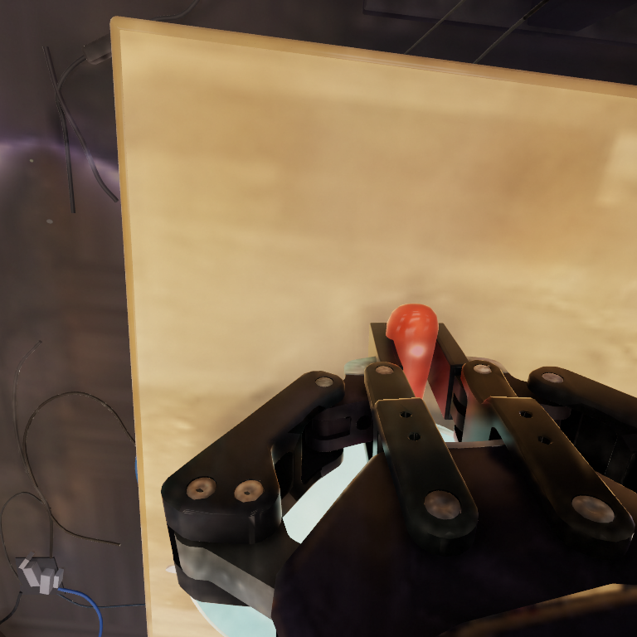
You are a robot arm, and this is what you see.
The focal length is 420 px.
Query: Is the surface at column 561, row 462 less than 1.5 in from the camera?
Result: No
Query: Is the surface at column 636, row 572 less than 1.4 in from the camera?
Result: No
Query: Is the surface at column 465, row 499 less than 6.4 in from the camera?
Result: Yes
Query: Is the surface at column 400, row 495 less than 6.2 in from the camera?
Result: Yes
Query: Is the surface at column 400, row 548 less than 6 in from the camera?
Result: Yes
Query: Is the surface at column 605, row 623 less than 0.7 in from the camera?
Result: No
